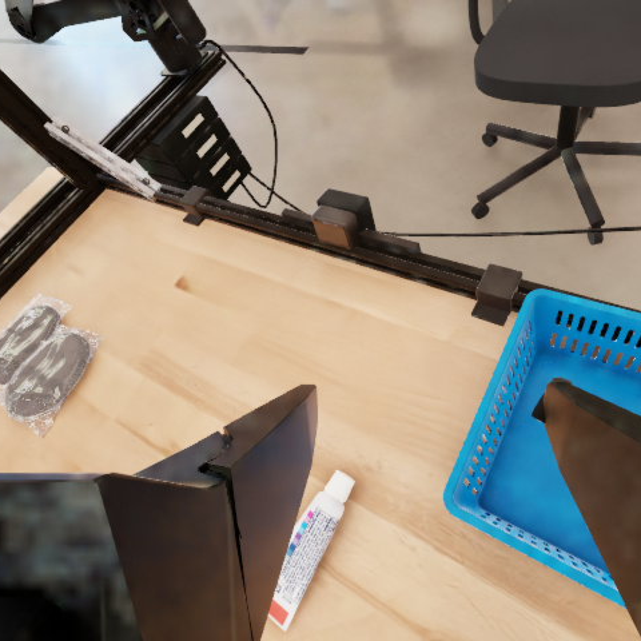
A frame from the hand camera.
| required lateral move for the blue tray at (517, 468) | right |
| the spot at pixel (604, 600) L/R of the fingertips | right |
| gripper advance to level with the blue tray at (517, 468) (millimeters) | 140 |
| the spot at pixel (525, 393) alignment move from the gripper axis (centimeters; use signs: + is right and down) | [9, 9] |
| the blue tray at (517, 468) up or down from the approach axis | down |
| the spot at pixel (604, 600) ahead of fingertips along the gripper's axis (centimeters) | 8 |
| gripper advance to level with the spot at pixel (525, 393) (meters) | 0.18 |
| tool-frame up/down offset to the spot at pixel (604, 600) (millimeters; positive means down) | 172 |
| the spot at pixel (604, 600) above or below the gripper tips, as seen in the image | below |
